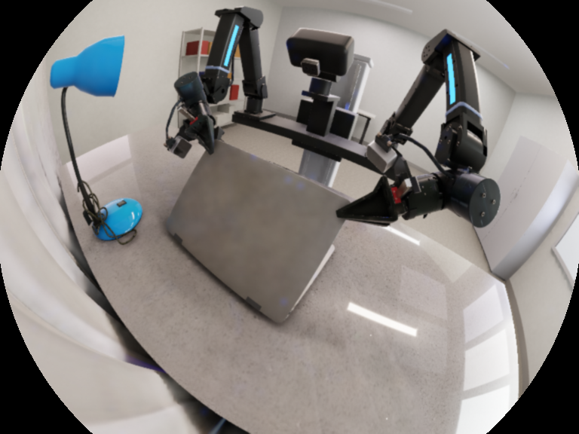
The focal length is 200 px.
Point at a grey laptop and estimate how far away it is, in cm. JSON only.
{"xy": [280, 242], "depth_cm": 29.5}
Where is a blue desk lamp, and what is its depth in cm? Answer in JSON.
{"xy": [106, 80], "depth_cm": 18.0}
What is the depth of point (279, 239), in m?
0.296
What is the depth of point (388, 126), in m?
0.493
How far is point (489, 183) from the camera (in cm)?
14.8
